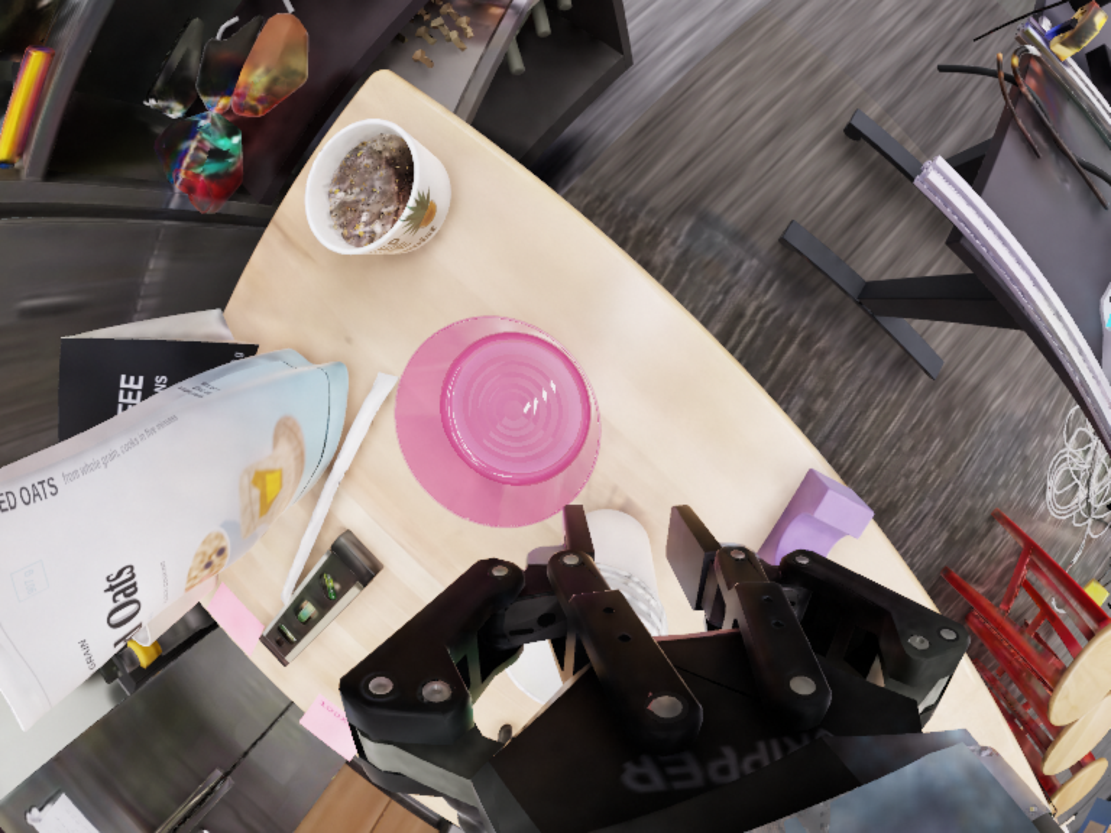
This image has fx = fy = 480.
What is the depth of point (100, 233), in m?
0.354
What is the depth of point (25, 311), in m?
0.296
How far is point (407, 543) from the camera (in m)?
0.344
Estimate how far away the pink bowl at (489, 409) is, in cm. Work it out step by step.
True size ≈ 12.3 cm
Edge pixels: (420, 345), (574, 498)
Apparent size = sqrt((574 - 420)^2 + (498 - 345)^2) = 217 px
Depth = focal length * true size / apparent size = 480 * 12.3 / 217 = 27.2 cm
